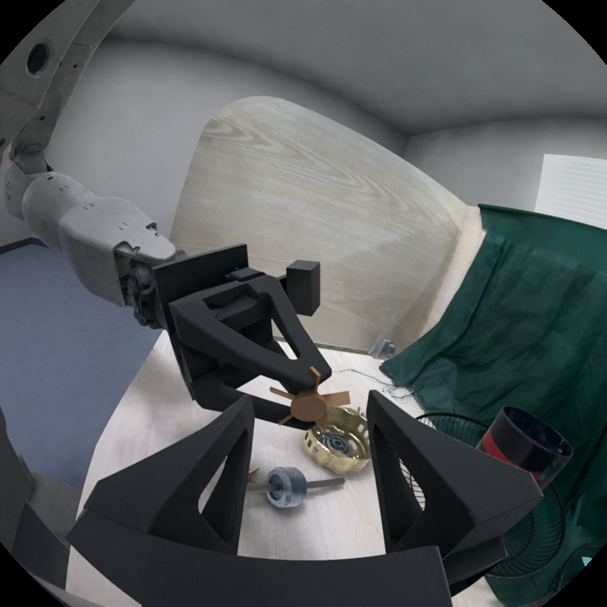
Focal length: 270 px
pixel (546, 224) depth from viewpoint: 353 millimetres
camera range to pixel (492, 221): 493 millimetres
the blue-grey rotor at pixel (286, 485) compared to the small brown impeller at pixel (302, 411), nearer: the small brown impeller
